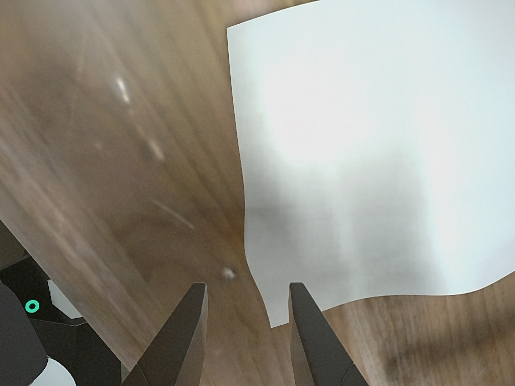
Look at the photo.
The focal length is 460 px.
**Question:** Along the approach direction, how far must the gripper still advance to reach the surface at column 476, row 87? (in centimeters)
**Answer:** It's 8.3 centimeters.

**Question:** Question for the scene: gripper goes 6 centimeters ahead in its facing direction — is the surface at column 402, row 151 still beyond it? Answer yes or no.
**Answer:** Yes.

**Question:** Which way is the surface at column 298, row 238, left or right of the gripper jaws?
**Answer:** Hmm, right.

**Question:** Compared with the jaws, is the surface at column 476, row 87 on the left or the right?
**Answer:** right

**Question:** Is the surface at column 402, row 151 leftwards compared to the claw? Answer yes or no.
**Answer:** No.

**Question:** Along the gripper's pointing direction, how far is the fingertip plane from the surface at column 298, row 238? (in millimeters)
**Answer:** The surface at column 298, row 238: 58 millimeters.

